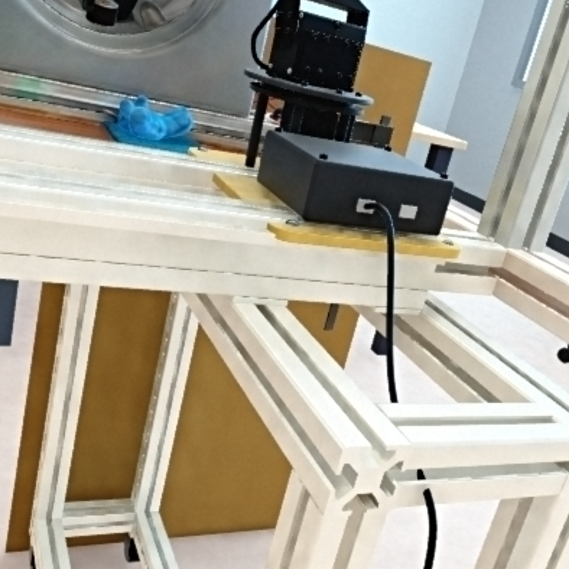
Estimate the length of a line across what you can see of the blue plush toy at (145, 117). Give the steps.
Physical span ≈ 7.4 cm
Endpoints: (119, 110), (190, 129)
Span in pixels = √((190 - 119)² + (129 - 110)²) = 73 px
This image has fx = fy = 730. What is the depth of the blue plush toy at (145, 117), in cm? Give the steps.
Depth = focal length × physical span / span in pixels = 730 × 7.4 / 73 = 74.0 cm
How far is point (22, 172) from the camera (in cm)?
40.1
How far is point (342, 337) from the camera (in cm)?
128.6
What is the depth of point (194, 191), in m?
0.542
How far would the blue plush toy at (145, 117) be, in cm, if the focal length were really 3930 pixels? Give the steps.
Depth = focal length × physical span / span in pixels = 3930 × 7.4 / 73 = 398.4 cm
